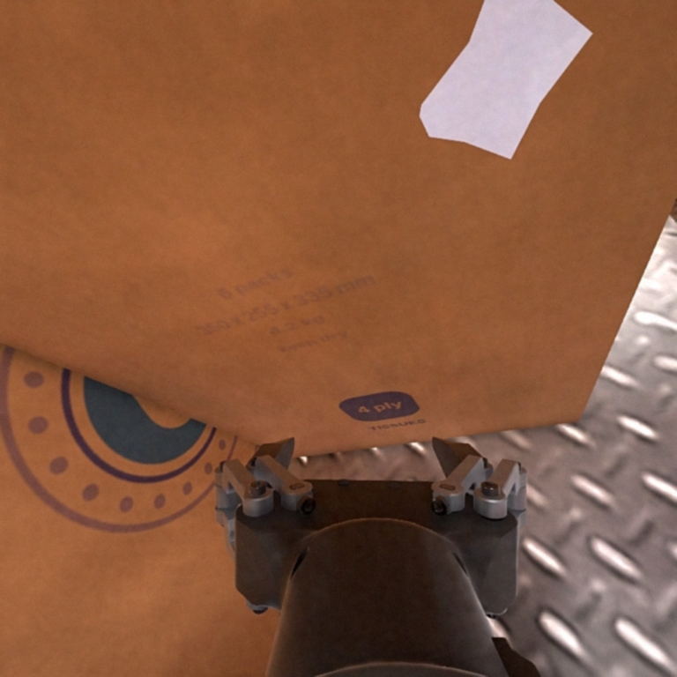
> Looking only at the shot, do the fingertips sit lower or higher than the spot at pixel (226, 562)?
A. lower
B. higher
B. higher
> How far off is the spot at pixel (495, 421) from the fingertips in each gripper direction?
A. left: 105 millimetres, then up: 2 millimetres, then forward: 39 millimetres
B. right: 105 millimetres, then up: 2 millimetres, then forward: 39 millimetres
B. right: 105 millimetres, then up: 2 millimetres, then forward: 39 millimetres
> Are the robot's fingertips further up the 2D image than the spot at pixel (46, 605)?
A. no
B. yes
B. yes
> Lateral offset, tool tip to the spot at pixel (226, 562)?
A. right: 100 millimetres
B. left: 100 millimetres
B. left: 100 millimetres
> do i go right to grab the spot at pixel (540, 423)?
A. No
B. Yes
B. Yes
